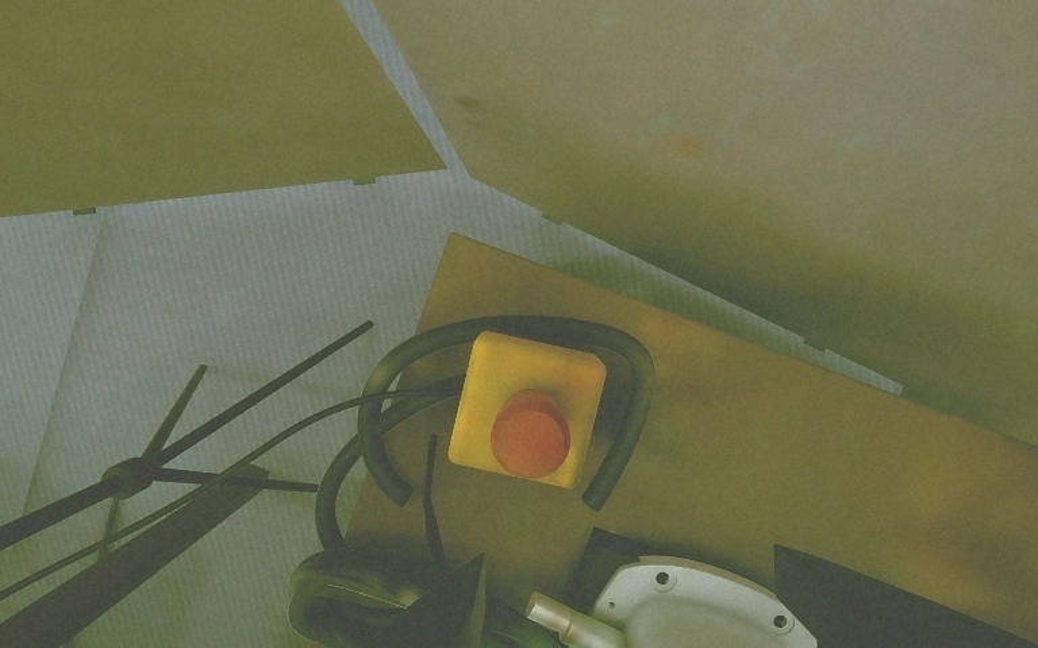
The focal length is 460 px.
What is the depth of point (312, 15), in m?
0.348
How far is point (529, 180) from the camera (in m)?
0.639
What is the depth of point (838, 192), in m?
0.286
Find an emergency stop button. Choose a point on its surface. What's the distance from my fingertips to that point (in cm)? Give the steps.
Where the fingertips would meet: at (622, 570), depth ≈ 13.3 cm
Emergency stop button: at (504, 396), depth ≈ 24.8 cm
Ahead = object depth - fingertip depth = 24.8 - 13.3 = 11.5 cm
Right of the fingertips ≈ -3.7 cm
Down from the fingertips ≈ -3.2 cm
Total distance = √(ahead² + right² + down²) = √(11.5² + (-3.7)² + (-3.2)²) = 12.5 cm
